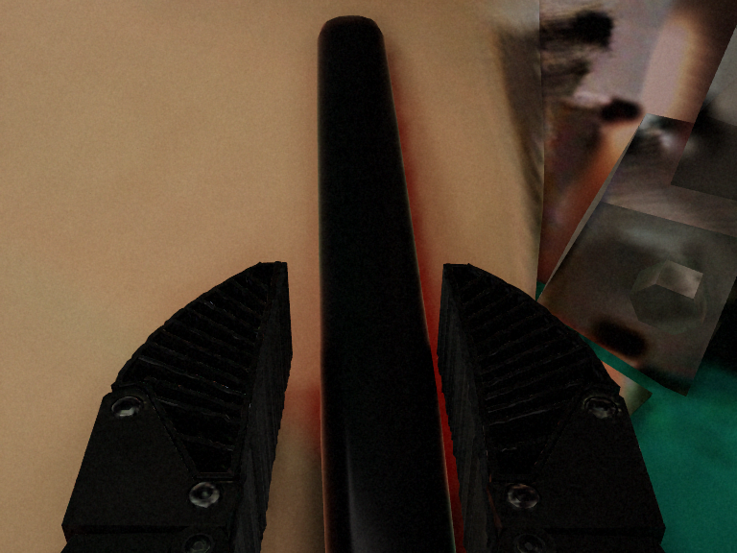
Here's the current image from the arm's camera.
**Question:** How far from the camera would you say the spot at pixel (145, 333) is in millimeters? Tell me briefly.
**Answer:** 204 millimeters or so.

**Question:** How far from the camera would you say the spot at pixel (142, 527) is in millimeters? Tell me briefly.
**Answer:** 118 millimeters or so.

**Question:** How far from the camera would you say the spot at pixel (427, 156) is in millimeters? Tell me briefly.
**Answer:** 242 millimeters or so.

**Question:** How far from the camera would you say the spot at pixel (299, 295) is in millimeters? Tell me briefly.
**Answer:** 212 millimeters or so.

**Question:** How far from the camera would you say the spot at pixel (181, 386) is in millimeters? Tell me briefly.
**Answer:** 142 millimeters or so.

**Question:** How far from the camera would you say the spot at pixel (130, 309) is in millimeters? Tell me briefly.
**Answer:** 209 millimeters or so.

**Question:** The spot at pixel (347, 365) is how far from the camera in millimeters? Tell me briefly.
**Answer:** Estimated at 175 millimeters.

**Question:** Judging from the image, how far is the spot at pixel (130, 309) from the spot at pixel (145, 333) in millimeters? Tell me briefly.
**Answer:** approx 9 millimeters

